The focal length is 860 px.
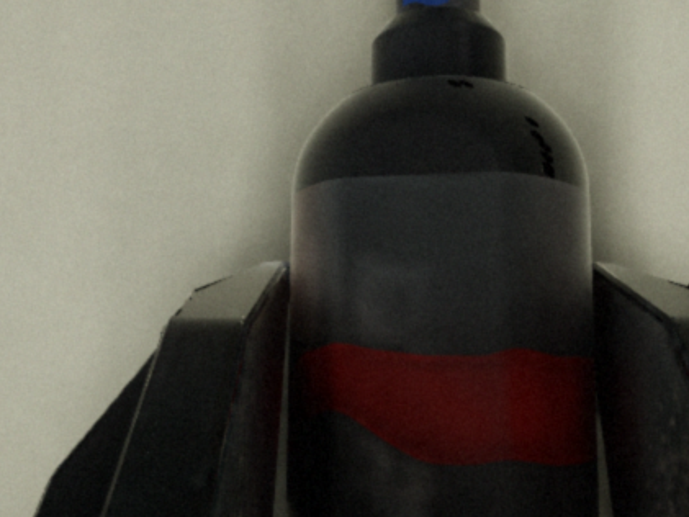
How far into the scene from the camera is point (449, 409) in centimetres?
8.2

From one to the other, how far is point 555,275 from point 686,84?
4.4cm

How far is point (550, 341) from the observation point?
0.275 ft

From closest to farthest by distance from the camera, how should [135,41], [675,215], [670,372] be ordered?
[670,372]
[675,215]
[135,41]

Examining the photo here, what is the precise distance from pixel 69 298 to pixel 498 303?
0.234ft

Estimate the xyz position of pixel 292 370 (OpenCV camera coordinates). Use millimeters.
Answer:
(-6, 12, 93)

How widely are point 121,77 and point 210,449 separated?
0.082 m

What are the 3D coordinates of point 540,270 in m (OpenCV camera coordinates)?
(0.019, 0.001, 0.084)

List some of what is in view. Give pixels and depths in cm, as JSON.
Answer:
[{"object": "electric screwdriver", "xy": [483, 447], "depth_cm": 8.1}]

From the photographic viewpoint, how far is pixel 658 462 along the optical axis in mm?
78

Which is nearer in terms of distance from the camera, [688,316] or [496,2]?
[688,316]

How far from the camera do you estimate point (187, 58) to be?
0.422 feet

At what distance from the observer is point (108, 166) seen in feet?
0.424

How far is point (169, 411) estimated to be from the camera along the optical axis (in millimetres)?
67

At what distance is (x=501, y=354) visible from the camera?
81 millimetres

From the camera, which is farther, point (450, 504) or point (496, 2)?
point (496, 2)

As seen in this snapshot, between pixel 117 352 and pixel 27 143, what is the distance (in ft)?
0.118

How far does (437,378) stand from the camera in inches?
3.24
